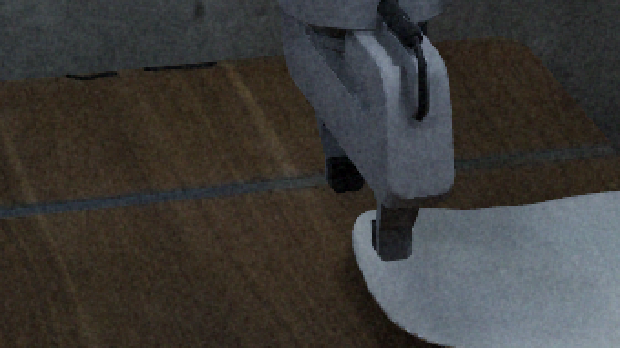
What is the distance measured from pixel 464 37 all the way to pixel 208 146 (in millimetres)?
270

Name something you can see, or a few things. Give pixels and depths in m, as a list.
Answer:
- white plate [482, 285]: 2.051 m

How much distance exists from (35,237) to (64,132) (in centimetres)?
17.6

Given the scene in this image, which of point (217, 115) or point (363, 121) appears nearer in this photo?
point (363, 121)

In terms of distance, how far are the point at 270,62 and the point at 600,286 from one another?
1.449ft

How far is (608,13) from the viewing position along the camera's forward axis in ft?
8.124

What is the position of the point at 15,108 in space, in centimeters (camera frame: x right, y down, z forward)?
(-20.2, -4.5, 233.4)

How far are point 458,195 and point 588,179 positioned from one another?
0.089 metres

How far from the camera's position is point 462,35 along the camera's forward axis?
2456 millimetres

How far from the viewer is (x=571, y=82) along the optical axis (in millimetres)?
2490

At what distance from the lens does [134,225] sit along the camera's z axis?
84.63 inches

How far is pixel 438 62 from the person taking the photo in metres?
1.659

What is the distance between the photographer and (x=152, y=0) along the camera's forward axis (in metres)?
2.389

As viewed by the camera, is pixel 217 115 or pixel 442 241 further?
pixel 217 115

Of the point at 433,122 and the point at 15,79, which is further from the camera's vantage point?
the point at 15,79

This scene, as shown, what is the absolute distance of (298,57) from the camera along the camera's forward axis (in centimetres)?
181.0

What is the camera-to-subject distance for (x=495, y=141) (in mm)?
2278

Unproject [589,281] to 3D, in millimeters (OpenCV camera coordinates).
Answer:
(168, 65, 2057)
